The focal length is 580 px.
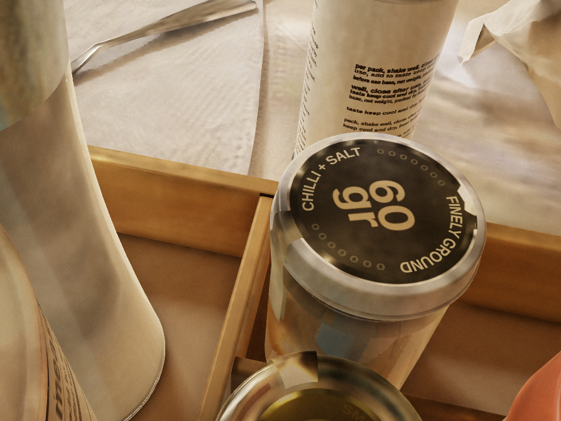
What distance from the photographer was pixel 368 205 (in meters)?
0.147

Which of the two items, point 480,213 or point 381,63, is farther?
point 381,63

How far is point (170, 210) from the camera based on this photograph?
22.1 centimetres

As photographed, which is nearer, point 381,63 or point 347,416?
point 347,416

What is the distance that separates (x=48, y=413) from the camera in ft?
0.204

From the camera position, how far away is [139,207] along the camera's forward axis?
0.732 feet

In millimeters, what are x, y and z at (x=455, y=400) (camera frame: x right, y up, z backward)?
(61, -66, -206)

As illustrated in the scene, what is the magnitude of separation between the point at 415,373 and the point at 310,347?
0.217ft

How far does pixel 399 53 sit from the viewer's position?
0.201m

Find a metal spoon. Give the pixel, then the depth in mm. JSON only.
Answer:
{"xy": [212, 12], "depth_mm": 344}

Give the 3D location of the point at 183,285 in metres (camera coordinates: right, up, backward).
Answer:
(-0.038, -0.029, -0.226)

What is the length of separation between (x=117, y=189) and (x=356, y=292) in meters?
0.119

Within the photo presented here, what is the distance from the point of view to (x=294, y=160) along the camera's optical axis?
15.5cm

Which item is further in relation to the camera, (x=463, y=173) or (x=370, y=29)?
(x=463, y=173)

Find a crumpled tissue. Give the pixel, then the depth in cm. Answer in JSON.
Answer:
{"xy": [534, 40], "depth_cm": 27.7}

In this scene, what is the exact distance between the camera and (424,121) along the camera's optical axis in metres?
0.310

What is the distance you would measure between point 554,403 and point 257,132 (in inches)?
8.88

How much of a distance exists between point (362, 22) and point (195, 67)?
14.6cm

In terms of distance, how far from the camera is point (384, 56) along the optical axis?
202 mm
